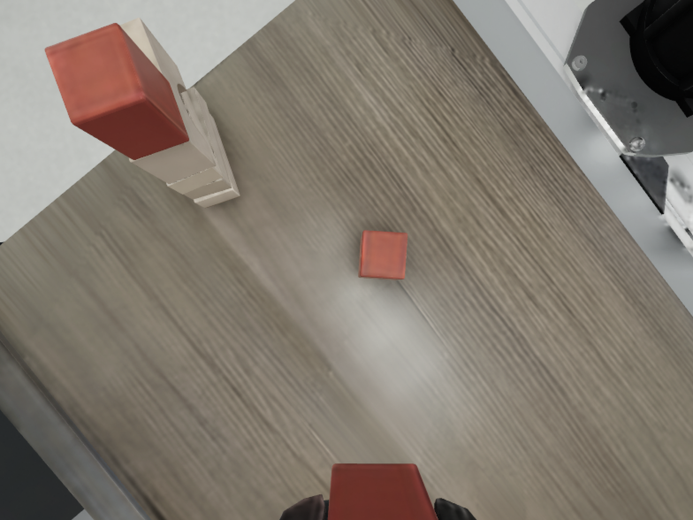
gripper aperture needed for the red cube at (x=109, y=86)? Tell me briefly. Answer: It measures about 4.3 centimetres.
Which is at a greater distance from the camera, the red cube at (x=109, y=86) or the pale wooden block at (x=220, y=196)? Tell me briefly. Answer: That would be the pale wooden block.
